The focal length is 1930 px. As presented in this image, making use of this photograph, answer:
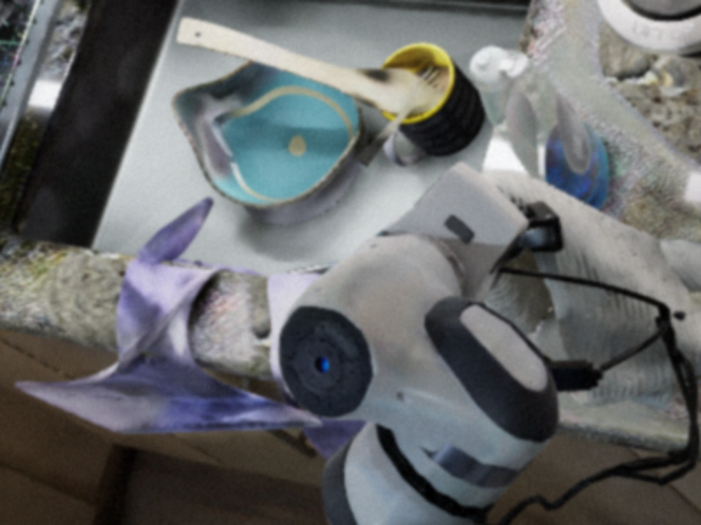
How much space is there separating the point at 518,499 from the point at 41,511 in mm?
737

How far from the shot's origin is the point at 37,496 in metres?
2.626

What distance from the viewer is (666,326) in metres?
1.339

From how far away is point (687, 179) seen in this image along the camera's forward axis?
167.5 centimetres

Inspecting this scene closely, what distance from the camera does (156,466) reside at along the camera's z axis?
2.866 m

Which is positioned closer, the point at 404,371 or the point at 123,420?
the point at 404,371

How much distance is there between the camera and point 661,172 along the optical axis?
1.689 meters

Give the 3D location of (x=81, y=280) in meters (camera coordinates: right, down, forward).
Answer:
(-0.268, 0.018, 1.933)

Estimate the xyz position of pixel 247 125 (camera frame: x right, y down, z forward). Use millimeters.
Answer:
(-110, -147, 2073)

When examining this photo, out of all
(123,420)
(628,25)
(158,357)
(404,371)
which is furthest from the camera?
(123,420)

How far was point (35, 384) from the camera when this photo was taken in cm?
212.8

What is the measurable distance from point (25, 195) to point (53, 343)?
0.221 metres

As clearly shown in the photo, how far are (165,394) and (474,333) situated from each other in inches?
31.16

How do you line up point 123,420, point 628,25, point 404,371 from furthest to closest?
1. point 123,420
2. point 628,25
3. point 404,371

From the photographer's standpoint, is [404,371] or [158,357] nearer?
[404,371]

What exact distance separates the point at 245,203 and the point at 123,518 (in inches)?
40.26

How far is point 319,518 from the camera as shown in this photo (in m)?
2.713

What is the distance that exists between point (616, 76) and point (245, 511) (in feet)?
3.990

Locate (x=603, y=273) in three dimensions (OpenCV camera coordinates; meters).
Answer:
(0.192, 0.009, 1.457)

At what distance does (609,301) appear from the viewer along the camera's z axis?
146.4 cm

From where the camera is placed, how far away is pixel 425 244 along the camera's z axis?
4.138 feet

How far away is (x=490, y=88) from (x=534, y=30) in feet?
0.923
